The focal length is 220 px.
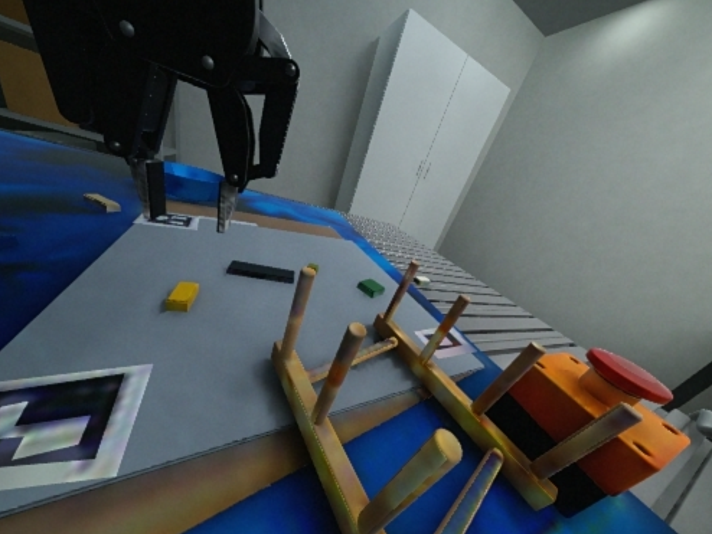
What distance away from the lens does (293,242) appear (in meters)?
0.42

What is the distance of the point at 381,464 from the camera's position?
139mm

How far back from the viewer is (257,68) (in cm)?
12.1

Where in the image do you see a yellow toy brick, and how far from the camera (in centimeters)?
[182, 294], 19.5 centimeters

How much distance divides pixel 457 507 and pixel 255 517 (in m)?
0.11

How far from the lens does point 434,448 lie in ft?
0.21

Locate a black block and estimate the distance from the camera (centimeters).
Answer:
(234, 268), 26.3 centimeters

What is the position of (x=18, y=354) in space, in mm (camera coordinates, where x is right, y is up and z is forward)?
(-201, -53, 127)

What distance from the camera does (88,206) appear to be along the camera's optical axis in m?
0.32

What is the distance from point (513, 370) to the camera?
149 mm

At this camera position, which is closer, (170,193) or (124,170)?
(170,193)

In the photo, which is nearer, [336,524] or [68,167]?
[336,524]

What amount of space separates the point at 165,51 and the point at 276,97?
5.1 centimetres

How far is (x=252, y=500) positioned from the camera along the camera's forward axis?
0.353ft

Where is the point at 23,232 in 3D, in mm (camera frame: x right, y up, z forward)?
(-351, 35, 228)

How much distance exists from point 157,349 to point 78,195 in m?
0.38

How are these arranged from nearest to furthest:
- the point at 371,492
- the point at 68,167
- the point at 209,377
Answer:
the point at 371,492, the point at 209,377, the point at 68,167

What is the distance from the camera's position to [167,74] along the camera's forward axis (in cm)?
13.4

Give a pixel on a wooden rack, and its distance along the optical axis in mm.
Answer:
[440,454], 64 mm

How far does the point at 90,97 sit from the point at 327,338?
0.22 m
